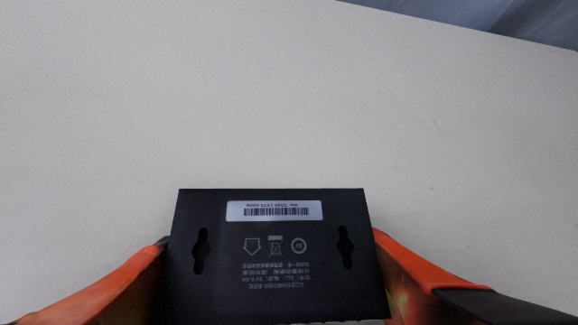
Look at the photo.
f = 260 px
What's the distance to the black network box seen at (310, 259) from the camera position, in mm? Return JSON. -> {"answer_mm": 103}
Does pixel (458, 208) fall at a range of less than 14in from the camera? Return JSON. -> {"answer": true}
